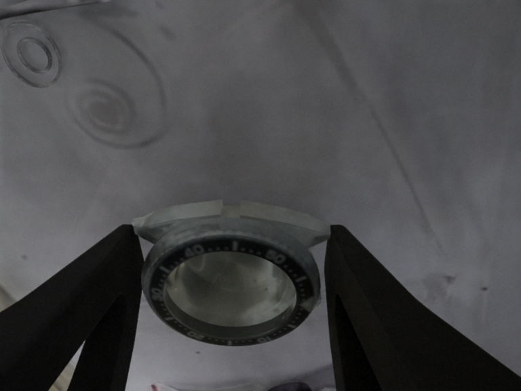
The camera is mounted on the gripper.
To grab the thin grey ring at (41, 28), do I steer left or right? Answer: left
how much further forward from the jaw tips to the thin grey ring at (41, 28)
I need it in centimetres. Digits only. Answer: 2.1
